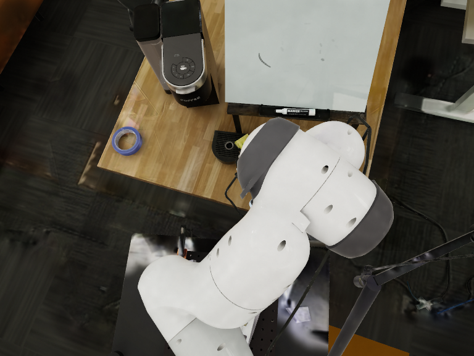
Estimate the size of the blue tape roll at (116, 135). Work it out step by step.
True span ~ 10.3 cm
Opposite edges: (116, 151), (137, 130)
Span in pixels = sqrt((137 - 116)**2 + (151 - 130)**2) = 30 px
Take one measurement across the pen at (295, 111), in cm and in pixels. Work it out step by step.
True span ~ 9.9 cm
Opposite edges: (274, 110), (309, 112)
Span in pixels = sqrt((309 - 274)**2 + (112 - 110)**2) = 35 px
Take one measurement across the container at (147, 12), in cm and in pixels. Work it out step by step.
True span ~ 8.1 cm
Opposite edges: (133, 22), (160, 22)
Span in pixels = 160 - 133 = 27 px
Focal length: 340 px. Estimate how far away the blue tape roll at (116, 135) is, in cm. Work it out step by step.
Depth = focal length * true span / span in pixels = 340 * 10.3 / 30 = 116.7 cm
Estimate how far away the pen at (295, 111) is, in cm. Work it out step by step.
Depth = focal length * true span / span in pixels = 340 * 9.9 / 35 = 96.2 cm
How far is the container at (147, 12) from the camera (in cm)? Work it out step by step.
Depth = focal length * true span / span in pixels = 340 * 8.1 / 27 = 102.0 cm
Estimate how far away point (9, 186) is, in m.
2.05
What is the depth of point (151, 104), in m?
1.27
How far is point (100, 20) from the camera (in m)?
2.35
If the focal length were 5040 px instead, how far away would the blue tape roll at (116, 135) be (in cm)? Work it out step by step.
Depth = focal length * true span / span in pixels = 5040 * 10.3 / 30 = 1730.4 cm
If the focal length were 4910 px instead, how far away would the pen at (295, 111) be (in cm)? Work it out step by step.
Depth = focal length * true span / span in pixels = 4910 * 9.9 / 35 = 1388.8 cm
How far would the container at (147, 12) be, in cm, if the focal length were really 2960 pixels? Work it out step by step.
Depth = focal length * true span / span in pixels = 2960 * 8.1 / 27 = 888.0 cm
